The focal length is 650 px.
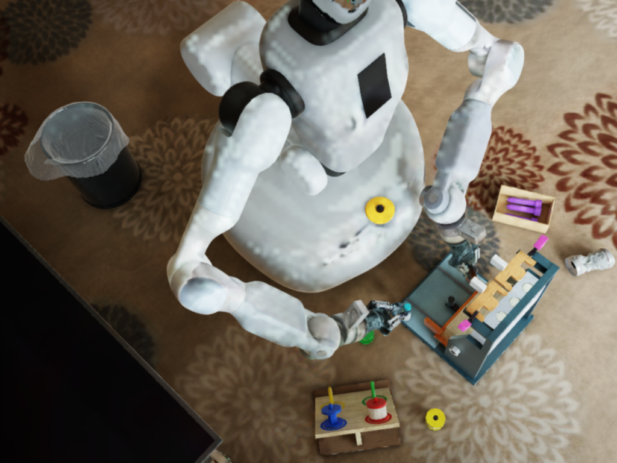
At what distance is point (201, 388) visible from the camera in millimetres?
1725

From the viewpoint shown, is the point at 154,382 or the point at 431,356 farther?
the point at 431,356

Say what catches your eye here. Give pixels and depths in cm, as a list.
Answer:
- grey crushed can (602, 257): 172.7 cm
- red spool (380, 415): 147.8 cm
- thin plastic liner (48, 161): 177.3 cm

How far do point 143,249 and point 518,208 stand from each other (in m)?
1.090

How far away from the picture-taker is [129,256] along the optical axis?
1.922 meters

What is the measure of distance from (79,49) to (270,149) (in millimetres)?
1448

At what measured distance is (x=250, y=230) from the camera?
64.18 inches

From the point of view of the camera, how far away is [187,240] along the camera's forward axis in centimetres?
125.9

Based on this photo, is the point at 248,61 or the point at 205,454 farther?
the point at 248,61

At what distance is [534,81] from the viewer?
2063 millimetres

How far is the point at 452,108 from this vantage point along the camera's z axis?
6.716 feet

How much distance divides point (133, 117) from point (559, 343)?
1469 millimetres

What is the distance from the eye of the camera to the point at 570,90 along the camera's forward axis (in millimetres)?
2035

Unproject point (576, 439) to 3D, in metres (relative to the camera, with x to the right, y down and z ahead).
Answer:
(0.649, 0.504, 1.580)

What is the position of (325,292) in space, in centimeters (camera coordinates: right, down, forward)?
(4.6, 17.0, 181.2)

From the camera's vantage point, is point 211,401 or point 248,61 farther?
point 211,401

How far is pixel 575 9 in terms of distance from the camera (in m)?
2.177

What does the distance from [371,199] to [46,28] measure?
1493mm
